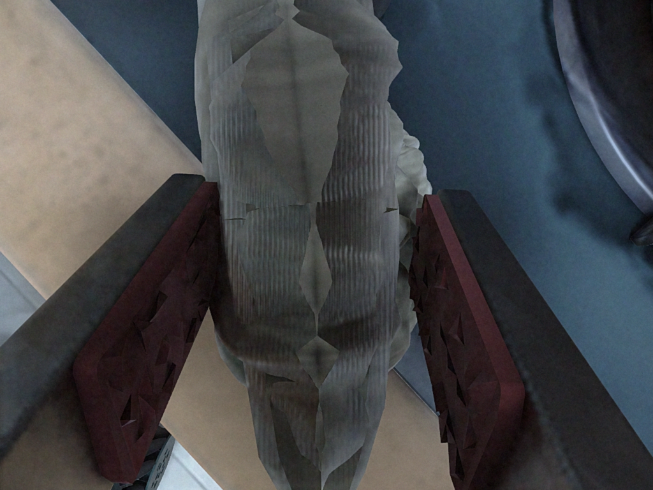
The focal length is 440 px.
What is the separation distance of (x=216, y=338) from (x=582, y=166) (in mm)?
156

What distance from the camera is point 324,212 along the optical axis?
47 mm

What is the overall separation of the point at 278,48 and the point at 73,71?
0.165 meters

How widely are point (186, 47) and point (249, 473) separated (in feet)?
0.542

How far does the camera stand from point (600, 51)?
0.170 m

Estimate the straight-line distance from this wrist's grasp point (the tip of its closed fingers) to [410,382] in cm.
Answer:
11.1

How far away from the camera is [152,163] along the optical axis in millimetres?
172

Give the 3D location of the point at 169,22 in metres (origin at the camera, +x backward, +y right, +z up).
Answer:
(-0.166, -0.060, 0.085)

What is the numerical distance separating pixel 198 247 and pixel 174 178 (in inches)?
0.54

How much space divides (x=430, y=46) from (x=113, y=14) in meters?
0.122

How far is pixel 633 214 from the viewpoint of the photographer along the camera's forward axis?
17.1 centimetres

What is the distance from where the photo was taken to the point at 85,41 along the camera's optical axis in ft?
0.567

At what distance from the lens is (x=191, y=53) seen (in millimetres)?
166

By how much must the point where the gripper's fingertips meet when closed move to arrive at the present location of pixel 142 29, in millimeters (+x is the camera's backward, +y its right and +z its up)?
(-92, -69, 79)

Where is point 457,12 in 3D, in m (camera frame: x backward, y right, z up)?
(-0.171, 0.051, 0.091)

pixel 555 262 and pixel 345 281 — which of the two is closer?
pixel 345 281

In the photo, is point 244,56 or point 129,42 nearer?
point 244,56

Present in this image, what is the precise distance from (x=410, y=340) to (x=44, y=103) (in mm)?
169

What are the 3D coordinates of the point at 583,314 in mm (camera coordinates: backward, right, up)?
(-169, 99, -27)

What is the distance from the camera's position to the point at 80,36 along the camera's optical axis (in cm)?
17.3

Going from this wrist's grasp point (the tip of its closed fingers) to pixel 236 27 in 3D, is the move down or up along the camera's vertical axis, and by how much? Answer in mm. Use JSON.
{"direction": "up", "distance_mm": 22}

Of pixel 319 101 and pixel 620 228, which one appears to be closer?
pixel 319 101

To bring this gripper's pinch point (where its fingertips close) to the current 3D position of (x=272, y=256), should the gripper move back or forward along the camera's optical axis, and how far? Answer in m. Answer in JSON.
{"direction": "back", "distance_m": 0.025}

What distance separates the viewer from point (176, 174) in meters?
0.069

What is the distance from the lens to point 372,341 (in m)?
0.050
